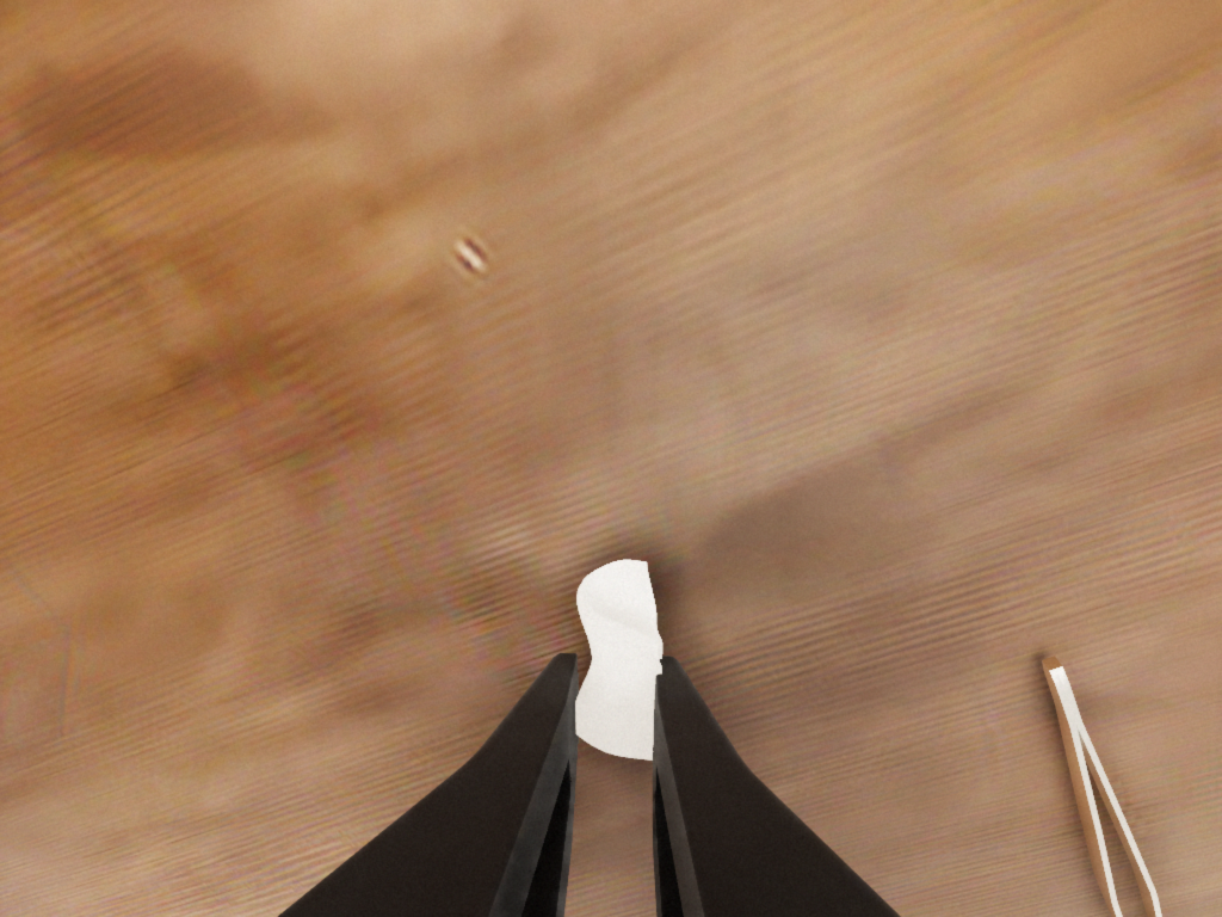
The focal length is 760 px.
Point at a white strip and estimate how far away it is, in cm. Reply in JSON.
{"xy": [604, 594], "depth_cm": 10.4}
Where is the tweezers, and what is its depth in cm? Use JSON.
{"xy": [1074, 739], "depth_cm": 12.2}
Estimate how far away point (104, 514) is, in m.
0.118
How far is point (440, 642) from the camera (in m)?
0.127
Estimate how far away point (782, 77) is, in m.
0.090
